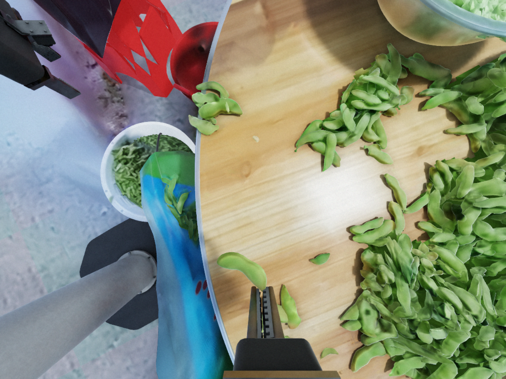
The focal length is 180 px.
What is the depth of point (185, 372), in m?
0.24
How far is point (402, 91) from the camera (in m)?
0.20
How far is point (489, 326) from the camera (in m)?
0.19
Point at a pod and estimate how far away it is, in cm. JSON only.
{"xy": [239, 261], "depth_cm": 12.0}
